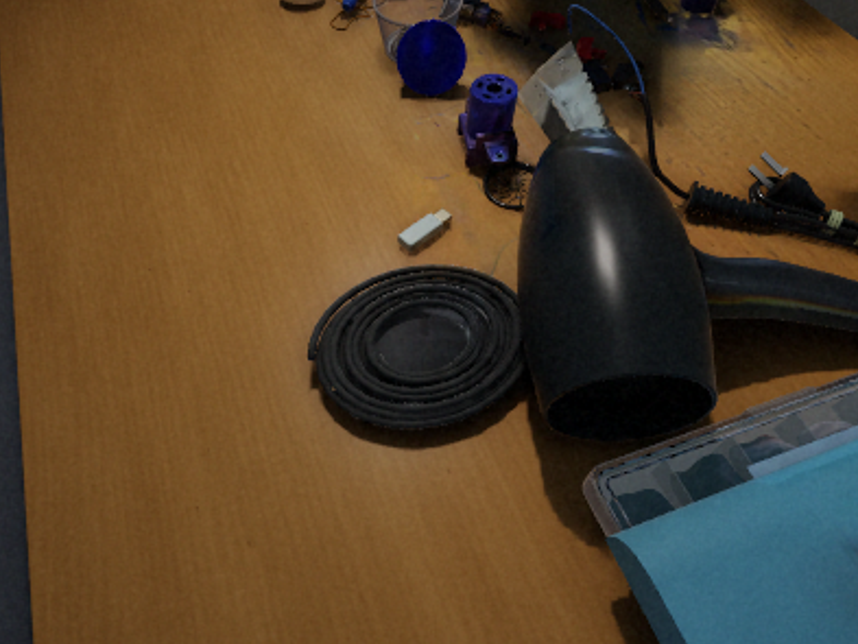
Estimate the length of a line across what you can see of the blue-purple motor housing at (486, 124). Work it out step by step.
Actual size ≈ 5.2 cm
Edges: (485, 74), (488, 163)
Size in pixels = √((488 - 485)² + (163 - 74)²) = 89 px
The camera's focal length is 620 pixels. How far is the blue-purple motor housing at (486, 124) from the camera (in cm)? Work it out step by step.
Distance = focal length × actual size / size in pixels = 620 × 5.2 / 89 = 36.2 cm
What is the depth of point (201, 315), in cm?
34.6
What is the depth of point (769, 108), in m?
0.418
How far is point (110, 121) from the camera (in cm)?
43.7
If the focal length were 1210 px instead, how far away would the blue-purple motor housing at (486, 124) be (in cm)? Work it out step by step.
Distance = focal length × actual size / size in pixels = 1210 × 5.2 / 89 = 70.7 cm
